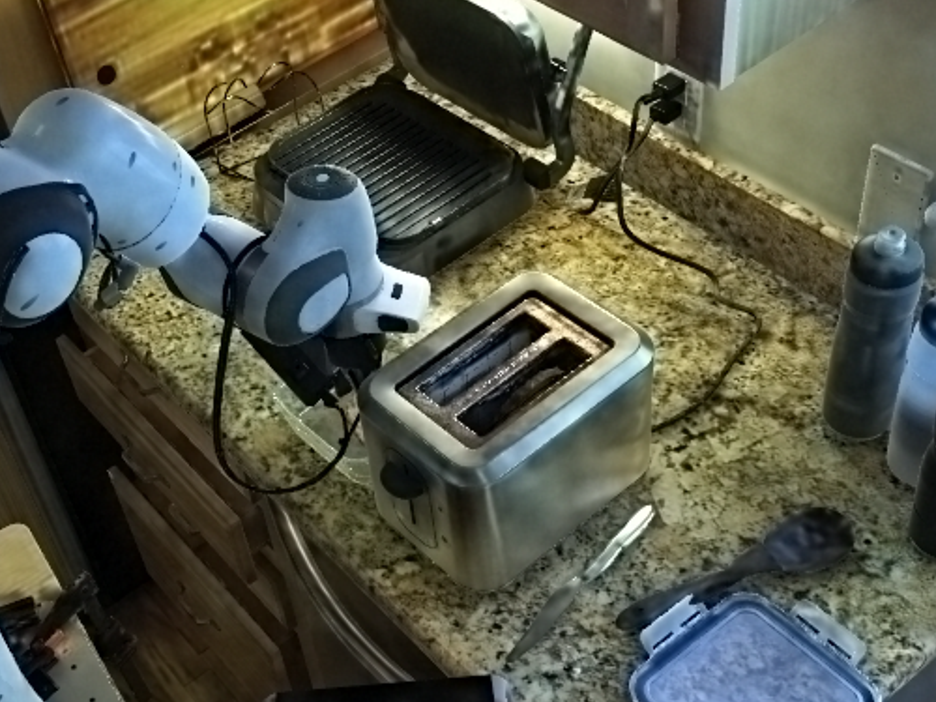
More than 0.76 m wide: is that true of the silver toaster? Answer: no
